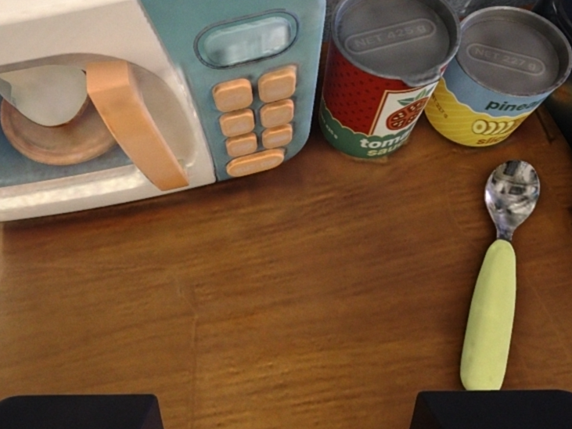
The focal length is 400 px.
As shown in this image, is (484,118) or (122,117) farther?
(484,118)

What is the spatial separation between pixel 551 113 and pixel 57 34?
0.306 m

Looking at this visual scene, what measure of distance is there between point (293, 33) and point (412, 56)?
81mm

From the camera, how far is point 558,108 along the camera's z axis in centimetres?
28.0

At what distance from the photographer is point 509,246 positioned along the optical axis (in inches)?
9.53

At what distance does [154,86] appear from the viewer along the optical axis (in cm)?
16.6

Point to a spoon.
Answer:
(502, 196)

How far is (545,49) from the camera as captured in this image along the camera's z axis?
24.7 cm

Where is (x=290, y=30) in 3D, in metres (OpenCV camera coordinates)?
(0.002, -0.073, 0.156)

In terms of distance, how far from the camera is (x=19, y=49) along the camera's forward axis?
131 millimetres

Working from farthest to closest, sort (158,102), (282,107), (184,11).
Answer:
1. (282,107)
2. (158,102)
3. (184,11)

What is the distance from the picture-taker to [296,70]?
182 millimetres

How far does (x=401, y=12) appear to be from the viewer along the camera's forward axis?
22.1 cm

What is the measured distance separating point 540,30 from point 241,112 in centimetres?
19.6

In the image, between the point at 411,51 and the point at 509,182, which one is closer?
the point at 411,51

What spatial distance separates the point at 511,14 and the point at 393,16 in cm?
8.7

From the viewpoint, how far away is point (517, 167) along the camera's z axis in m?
0.261

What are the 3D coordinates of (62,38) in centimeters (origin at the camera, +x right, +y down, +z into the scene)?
(-7.6, -6.0, 13.1)
